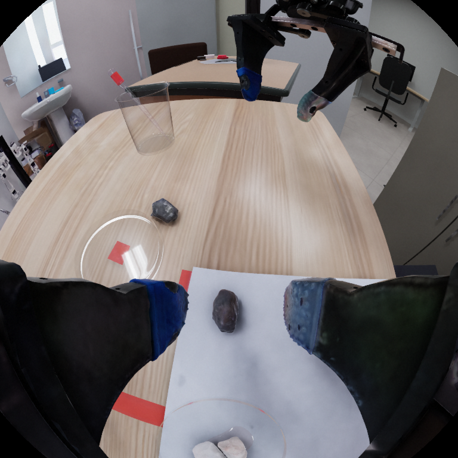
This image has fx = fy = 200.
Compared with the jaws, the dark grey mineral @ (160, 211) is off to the left.
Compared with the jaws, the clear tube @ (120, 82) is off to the left.
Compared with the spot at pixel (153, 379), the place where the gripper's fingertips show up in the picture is higher.
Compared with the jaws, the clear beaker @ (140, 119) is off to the left.
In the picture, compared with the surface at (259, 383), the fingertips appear higher.
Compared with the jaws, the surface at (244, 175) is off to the right.
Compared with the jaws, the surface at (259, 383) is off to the right.
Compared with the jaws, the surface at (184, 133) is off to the left.
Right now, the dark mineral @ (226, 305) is 1.5 in from the gripper tips.
